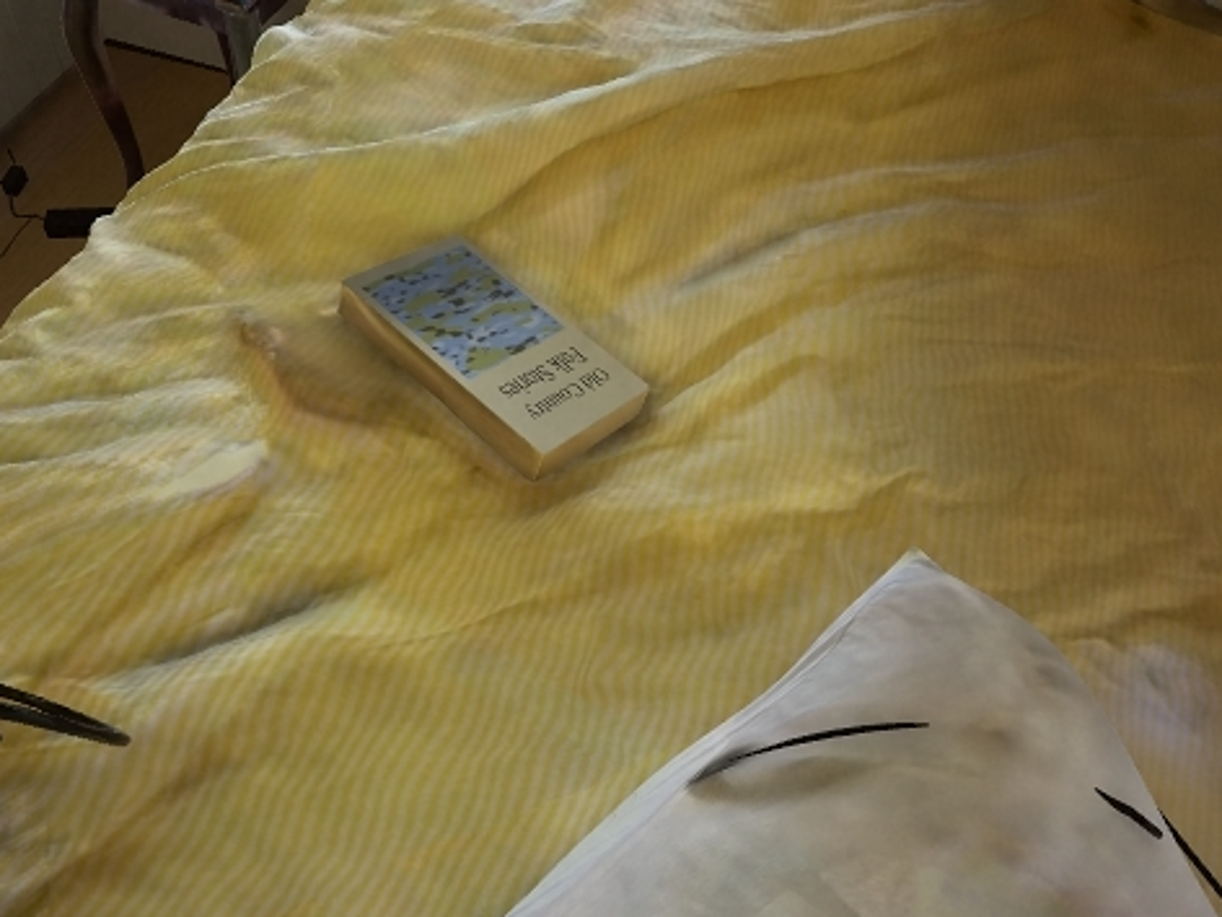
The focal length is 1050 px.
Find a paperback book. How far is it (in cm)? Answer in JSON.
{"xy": [516, 376], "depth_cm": 71.4}
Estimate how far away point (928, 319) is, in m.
0.766
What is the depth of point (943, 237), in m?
0.810
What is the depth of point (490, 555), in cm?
65.0
